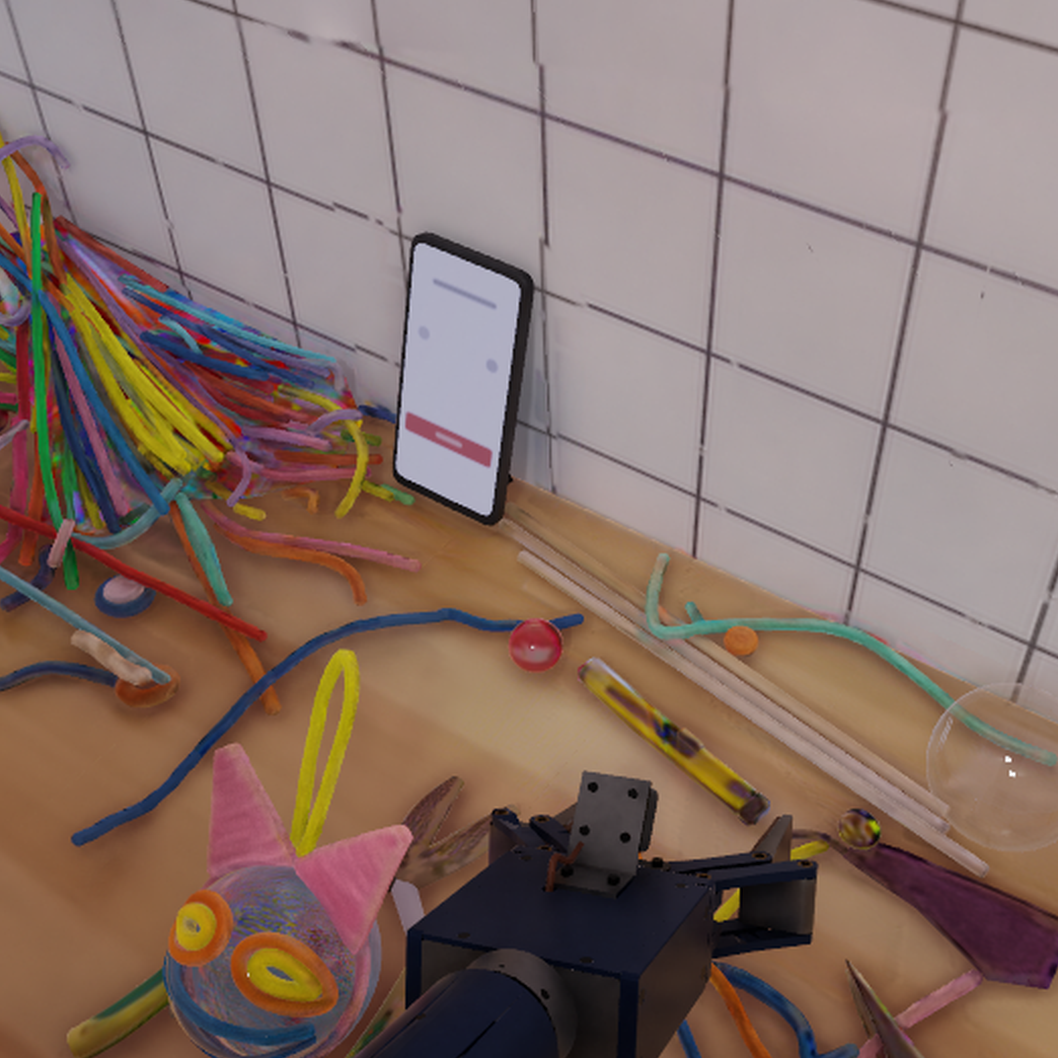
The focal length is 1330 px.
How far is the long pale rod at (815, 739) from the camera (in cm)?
71.4
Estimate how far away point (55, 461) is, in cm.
80.6
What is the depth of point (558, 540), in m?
0.781
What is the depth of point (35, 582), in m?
0.732
